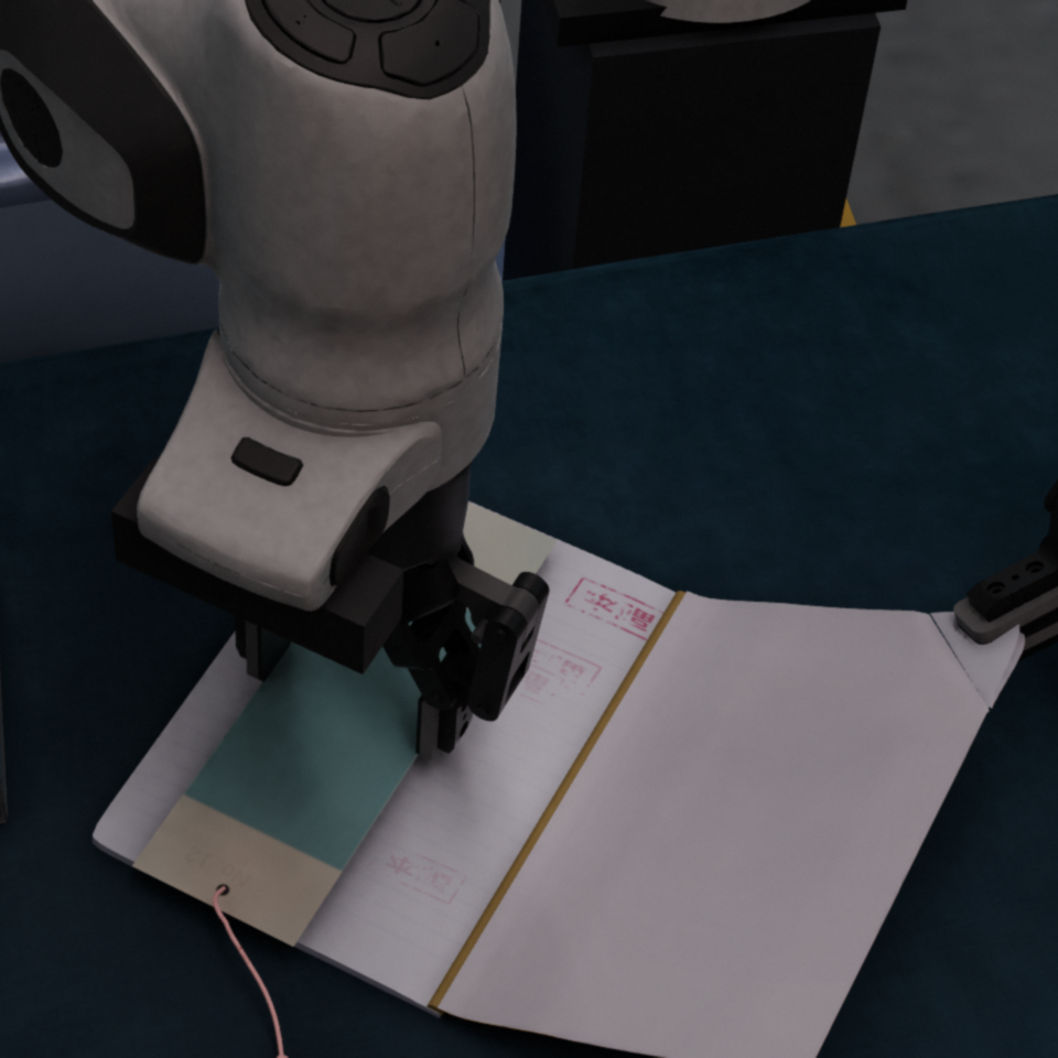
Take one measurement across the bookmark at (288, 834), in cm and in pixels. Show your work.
Real size ~ 6.6 cm
Edges: (185, 790), (349, 860)
Size in pixels = sqrt((349 - 185)**2 + (860 - 790)**2) = 178 px
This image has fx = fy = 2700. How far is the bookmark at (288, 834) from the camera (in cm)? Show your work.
Depth = focal length * real size / size in pixels = 2700 * 6.6 / 178 = 100.1 cm
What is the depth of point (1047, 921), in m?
0.970
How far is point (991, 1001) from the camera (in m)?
0.950
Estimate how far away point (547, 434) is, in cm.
111.1
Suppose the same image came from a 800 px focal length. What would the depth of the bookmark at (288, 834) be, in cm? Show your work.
Depth = focal length * real size / size in pixels = 800 * 6.6 / 178 = 29.7 cm
